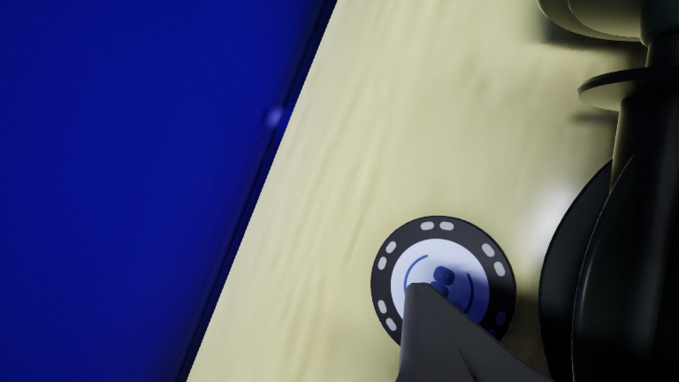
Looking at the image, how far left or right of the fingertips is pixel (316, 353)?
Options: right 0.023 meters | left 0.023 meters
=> left 0.023 meters
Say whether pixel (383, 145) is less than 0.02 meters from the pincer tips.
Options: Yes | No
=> No
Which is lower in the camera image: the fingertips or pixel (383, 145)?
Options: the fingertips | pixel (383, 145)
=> the fingertips
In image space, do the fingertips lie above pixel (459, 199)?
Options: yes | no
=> no
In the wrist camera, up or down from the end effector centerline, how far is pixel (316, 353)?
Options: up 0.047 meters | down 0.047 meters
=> down 0.047 meters
